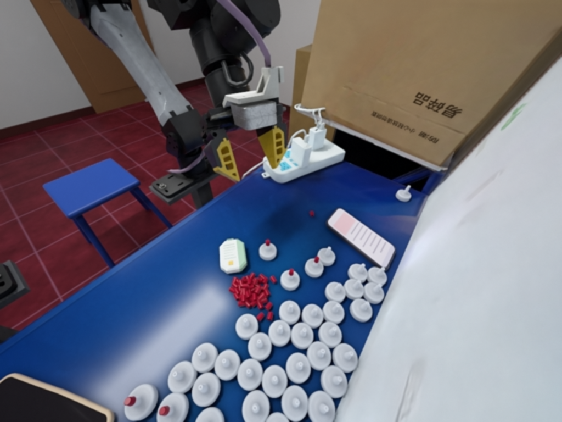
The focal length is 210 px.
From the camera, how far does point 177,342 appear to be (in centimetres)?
29.9

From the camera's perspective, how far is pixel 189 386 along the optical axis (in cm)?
25.9

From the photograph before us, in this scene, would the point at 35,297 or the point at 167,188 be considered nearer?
the point at 167,188

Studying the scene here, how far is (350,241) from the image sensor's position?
1.373ft

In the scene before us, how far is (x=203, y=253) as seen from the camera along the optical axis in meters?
0.40

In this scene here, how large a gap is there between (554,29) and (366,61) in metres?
0.27

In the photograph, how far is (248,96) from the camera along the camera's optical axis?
23.1 centimetres

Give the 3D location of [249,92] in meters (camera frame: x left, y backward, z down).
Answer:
(0.037, -0.254, -0.143)

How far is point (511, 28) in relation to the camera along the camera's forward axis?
1.053 ft

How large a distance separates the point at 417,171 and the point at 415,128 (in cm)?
12.7

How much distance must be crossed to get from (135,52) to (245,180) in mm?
316

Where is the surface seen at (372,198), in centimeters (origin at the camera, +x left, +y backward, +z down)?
(-22.6, -52.2, -3.1)

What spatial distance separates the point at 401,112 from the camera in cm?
47.1

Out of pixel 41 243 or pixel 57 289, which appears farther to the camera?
pixel 41 243

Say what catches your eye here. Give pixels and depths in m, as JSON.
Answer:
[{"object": "pink white phone", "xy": [341, 227], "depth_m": 0.442}, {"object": "white nozzle", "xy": [374, 272], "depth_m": 0.372}, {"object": "stool", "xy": [92, 190], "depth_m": 0.949}]

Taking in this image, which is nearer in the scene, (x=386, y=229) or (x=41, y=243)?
(x=386, y=229)

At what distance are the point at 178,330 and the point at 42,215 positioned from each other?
1.82 meters

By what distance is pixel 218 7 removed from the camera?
0.752ft
